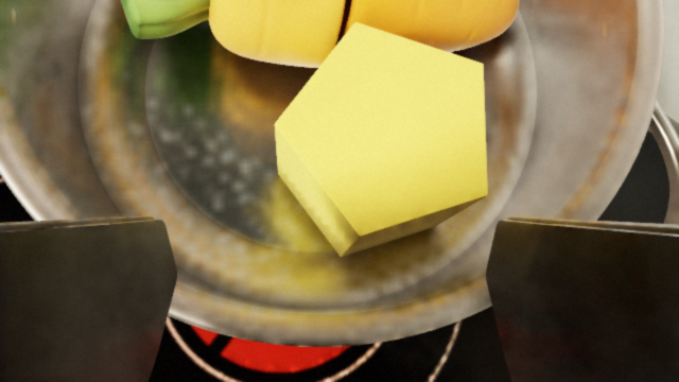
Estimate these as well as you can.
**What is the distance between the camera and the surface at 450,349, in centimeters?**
approximately 14.8 centimeters

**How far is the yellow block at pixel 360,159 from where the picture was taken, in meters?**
approximately 0.111 meters

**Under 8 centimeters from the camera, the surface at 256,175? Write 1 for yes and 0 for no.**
0

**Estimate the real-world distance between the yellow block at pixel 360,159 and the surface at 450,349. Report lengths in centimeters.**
approximately 6.2 centimeters

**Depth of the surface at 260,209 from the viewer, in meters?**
approximately 0.150 meters

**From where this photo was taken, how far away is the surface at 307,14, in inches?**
approximately 4.9 inches

